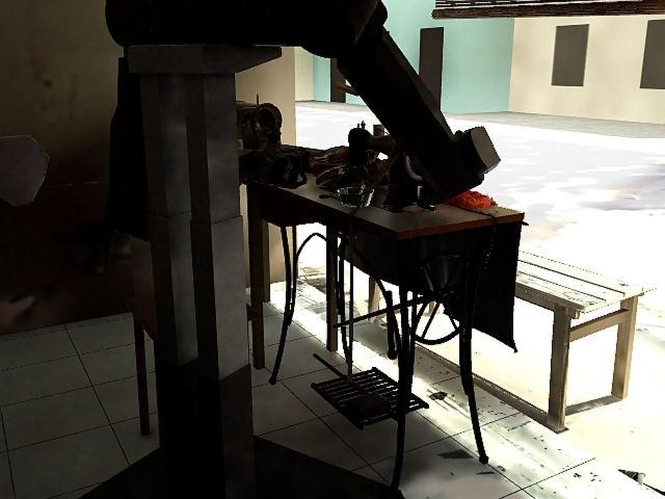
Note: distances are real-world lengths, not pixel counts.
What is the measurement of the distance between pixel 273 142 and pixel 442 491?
1.024m

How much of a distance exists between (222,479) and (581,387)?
6.023 feet

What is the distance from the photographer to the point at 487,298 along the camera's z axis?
6.097ft

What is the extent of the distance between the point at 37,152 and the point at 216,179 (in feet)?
5.970

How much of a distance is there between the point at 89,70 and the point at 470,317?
195.1 cm

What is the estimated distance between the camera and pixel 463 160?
3.664 feet

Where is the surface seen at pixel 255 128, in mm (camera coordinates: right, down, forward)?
(-275, -430, 2328)

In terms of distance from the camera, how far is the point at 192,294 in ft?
3.721

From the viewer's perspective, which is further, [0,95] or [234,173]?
[0,95]

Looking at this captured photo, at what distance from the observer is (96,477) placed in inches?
71.96

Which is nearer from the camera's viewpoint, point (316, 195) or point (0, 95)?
point (316, 195)

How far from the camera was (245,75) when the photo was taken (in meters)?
3.101

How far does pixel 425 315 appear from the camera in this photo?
328.2cm

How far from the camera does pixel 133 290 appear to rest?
302.5cm

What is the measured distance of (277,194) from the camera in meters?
2.031

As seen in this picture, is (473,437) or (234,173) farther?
(473,437)

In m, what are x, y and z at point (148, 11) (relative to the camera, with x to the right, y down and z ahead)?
(-0.315, -0.405, 1.119)

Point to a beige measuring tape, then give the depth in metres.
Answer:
(349, 252), 1.662 metres
